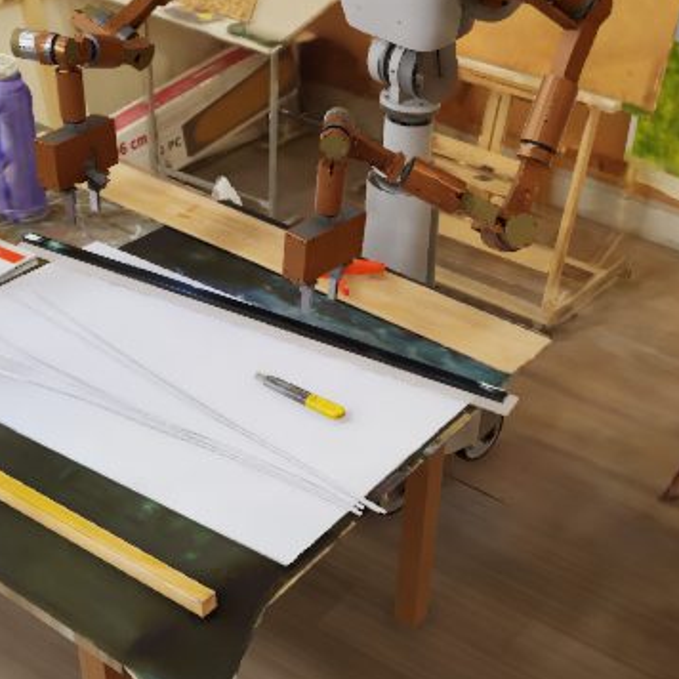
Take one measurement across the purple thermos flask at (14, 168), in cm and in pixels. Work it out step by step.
True size ≈ 27.0 cm
Edges: (0, 80), (23, 223)
Size in pixels = sqrt((23 - 0)^2 + (223 - 80)^2) = 145 px
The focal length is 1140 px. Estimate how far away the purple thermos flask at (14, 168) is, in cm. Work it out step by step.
Depth = focal length * true size / size in pixels = 1140 * 27.0 / 145 = 212.3 cm
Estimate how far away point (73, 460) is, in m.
1.645
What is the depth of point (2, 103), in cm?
205.7
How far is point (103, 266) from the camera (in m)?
2.072
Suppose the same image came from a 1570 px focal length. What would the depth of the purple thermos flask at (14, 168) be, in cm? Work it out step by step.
Depth = focal length * true size / size in pixels = 1570 * 27.0 / 145 = 292.3 cm
